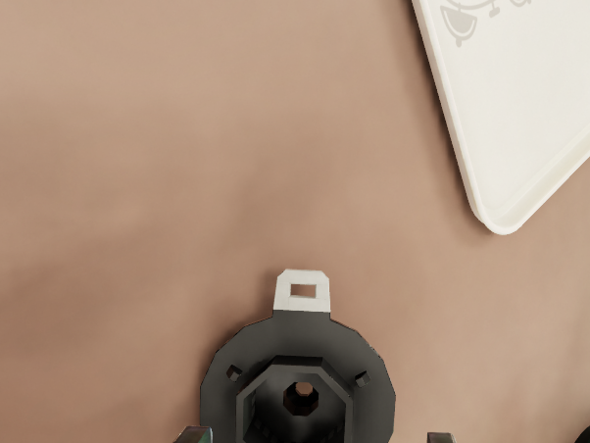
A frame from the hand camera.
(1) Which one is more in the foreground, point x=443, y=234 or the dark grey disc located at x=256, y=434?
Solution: The dark grey disc located at x=256, y=434.
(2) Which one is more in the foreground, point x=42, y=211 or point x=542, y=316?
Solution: Point x=42, y=211.
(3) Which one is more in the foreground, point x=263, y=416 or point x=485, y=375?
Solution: Point x=263, y=416.
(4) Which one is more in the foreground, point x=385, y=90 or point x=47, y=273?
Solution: Point x=47, y=273.
